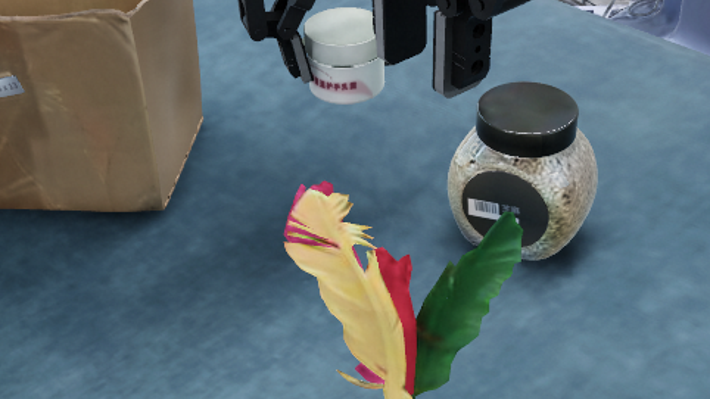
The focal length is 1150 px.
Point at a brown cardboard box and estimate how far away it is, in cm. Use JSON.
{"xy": [77, 64], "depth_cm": 75.2}
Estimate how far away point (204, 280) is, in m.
0.763
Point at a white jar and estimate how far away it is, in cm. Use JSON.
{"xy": [360, 75], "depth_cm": 75.6}
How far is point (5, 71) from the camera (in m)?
0.761
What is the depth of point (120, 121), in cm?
77.8
